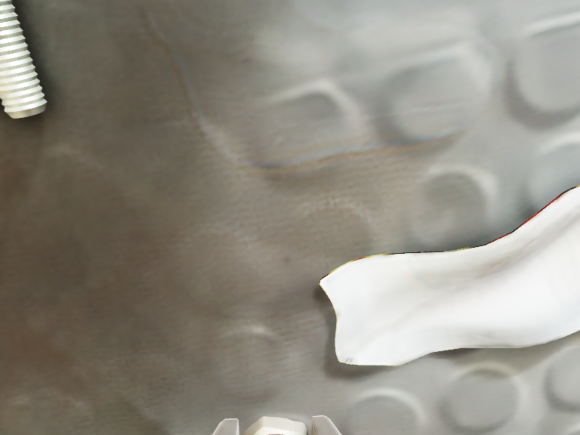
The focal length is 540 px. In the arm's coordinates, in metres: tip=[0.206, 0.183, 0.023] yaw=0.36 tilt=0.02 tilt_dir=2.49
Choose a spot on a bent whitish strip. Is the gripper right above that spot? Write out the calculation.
Bent whitish strip: at (379, 304)
Where the gripper would land: (274, 336)
Error right in the image ≈ 0.027 m
Error up in the image ≈ 0.010 m
Image right, in the arm's axes = (cos(yaw), sin(yaw)) = (cos(0.36), sin(0.36)) = (0.936, 0.352)
Image up, in the arm's axes = (-sin(yaw), cos(yaw)) = (-0.352, 0.936)
Move = error right × image right + error up × image up = 0.027 × (0.936, 0.352) + 0.010 × (-0.352, 0.936) = (0.022, 0.019) m
New position = tip + move = (0.206, 0.183) + (0.022, 0.019) = (0.228, 0.202) m
Distance to move = √(0.022² + 0.019²) = 0.029 m
Lined up (within 0.02 m)? 0.029 ≥ 0.02, so no
